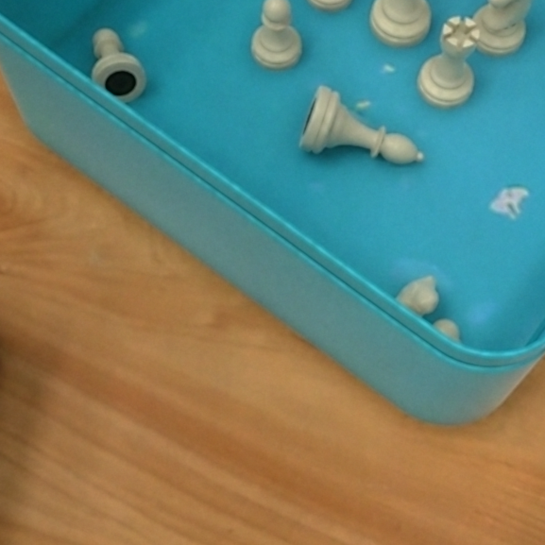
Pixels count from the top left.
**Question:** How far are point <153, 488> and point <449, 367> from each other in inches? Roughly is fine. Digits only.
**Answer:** 4

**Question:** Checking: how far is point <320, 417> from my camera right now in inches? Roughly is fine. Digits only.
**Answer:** 9

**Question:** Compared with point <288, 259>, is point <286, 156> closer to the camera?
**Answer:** no

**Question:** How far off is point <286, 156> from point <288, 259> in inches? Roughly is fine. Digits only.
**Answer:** 3

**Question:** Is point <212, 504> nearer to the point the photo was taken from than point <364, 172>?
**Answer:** yes

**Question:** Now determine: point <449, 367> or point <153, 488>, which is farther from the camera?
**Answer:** point <153, 488>

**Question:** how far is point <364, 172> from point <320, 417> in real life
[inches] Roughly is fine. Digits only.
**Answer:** 3

